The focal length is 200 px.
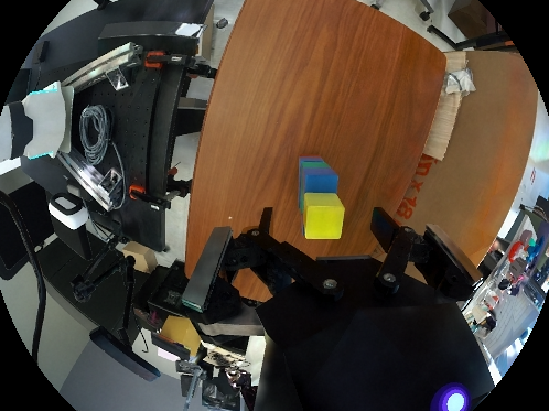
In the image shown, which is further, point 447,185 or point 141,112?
point 141,112

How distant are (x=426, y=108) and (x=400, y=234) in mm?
262

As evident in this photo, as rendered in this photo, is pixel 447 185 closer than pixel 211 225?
Yes

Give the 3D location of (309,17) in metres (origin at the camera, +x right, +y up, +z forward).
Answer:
(0.049, 0.264, 0.185)

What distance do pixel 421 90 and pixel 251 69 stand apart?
0.26 meters

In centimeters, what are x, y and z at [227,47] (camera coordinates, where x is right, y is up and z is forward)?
(-6.6, 22.2, 21.2)

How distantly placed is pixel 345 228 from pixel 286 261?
25.6 centimetres

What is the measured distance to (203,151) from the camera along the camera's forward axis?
0.28 meters

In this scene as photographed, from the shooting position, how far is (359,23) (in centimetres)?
18.1

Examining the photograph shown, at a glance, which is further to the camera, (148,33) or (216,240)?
(148,33)

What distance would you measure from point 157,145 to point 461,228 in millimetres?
519

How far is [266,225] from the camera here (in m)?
0.13

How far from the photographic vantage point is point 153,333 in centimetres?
76.2

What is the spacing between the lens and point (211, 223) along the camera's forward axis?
1.070ft

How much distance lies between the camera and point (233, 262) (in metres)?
0.11

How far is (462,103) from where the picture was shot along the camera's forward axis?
181mm

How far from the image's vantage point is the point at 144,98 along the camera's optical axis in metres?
0.27
